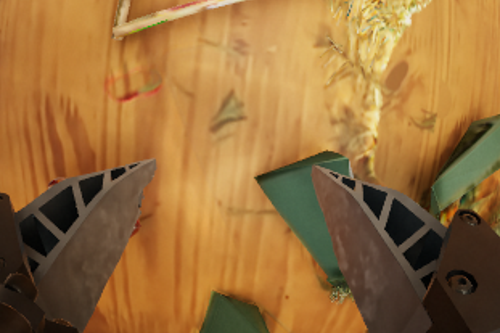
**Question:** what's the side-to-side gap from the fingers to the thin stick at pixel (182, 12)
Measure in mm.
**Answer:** 25 millimeters to the left

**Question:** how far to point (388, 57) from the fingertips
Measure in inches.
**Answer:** 4.7 inches

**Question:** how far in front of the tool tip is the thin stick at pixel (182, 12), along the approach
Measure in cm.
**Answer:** 4.1 centimeters

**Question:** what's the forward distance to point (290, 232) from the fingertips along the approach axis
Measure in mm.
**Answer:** 39 millimeters

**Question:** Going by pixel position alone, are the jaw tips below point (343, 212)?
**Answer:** no

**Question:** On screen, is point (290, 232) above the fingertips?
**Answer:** no

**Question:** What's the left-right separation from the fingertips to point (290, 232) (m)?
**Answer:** 0.032 meters to the right

